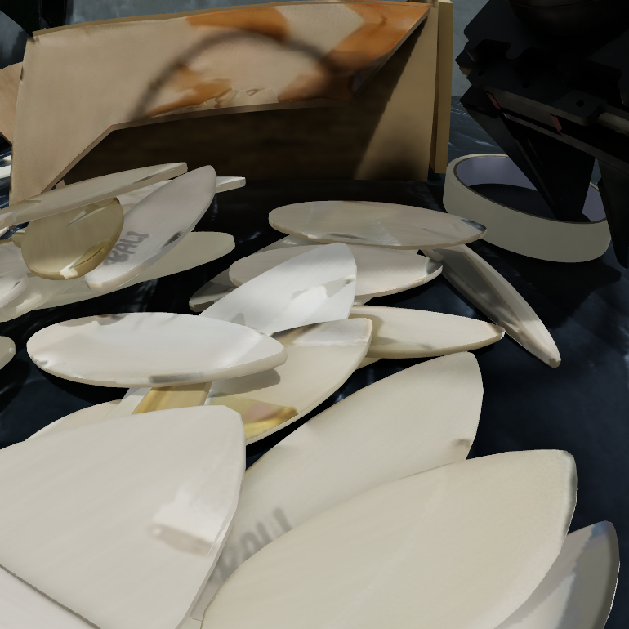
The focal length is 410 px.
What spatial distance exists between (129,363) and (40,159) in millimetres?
160

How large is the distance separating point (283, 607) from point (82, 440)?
0.151 ft

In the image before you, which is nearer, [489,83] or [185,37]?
[489,83]

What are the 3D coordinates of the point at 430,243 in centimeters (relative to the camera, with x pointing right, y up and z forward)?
(4.5, 2.7, 15.0)

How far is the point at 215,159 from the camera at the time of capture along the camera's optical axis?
0.210 m

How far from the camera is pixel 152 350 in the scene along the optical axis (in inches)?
3.68

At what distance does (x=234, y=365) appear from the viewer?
0.082 metres

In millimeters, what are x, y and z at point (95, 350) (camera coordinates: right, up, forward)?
(-59, -11, 99)

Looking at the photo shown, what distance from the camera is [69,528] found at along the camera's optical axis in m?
0.051

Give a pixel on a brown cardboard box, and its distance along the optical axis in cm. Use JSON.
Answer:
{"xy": [376, 85], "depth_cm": 18.3}

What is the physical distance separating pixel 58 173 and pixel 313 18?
0.150m

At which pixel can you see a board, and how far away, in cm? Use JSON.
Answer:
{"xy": [81, 247], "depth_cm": 10.4}

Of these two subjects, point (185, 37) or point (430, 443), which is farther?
point (185, 37)

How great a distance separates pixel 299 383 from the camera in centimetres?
9.2

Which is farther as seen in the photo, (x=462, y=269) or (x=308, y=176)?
(x=308, y=176)

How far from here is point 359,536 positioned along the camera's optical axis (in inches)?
2.58

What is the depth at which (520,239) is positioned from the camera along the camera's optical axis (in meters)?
0.152

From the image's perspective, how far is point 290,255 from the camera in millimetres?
144
